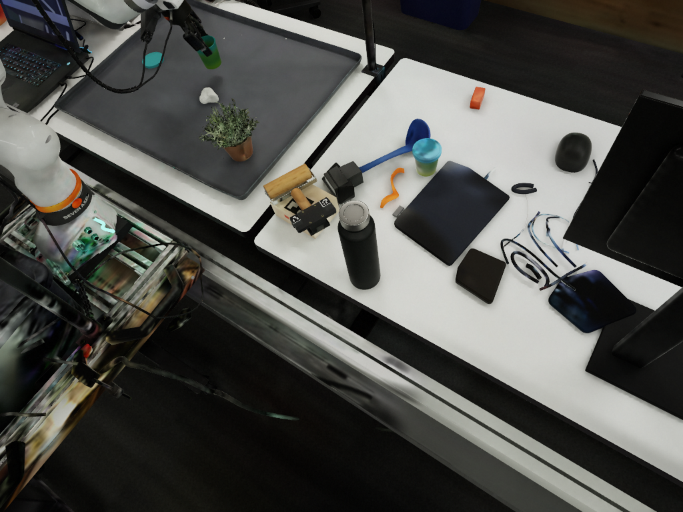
(1) How far off is the black tablet at pixel x=441, y=211 from whoever took this picture, in feet?
Solution: 3.8 ft.
(2) Tell me how far into the scene the black mouse at pixel x=571, y=147 sits, measured from the camera. Report lengths in feet.
Solution: 3.8 ft.
(3) How far away from the viewer does the surface at x=443, y=483 sit, in feet?
Solution: 5.1 ft.
(4) How far off is the green cup at pixel x=211, y=62 from whoever took this picture, in feet?
Solution: 4.7 ft.
